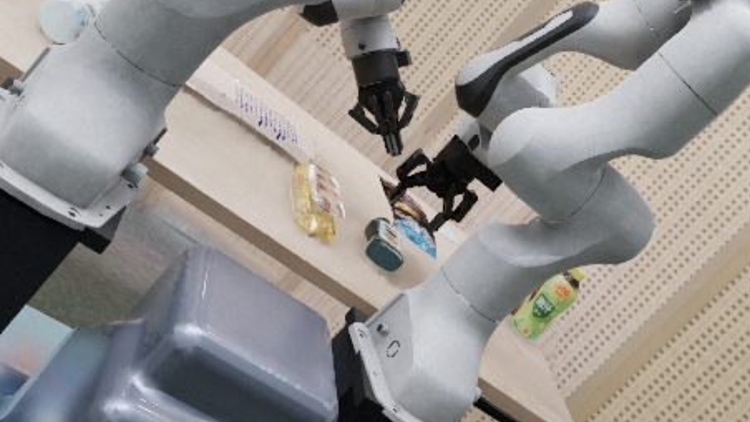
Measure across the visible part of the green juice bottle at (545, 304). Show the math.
Physical size ≈ 15.7 cm
Opposite edges: (519, 332), (573, 277)
Apparent size = √((573 - 519)² + (332 - 277)²) = 77 px
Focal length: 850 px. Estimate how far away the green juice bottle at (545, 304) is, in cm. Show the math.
Distance from the camera = focal length · physical size / apparent size = 850 · 15.7 / 77 = 173.3 cm
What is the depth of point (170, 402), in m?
0.81
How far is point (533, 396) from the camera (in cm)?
148.5
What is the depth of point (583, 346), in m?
2.06
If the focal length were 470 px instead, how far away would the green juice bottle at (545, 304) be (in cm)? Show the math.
Distance from the camera = focal length · physical size / apparent size = 470 · 15.7 / 77 = 95.8 cm
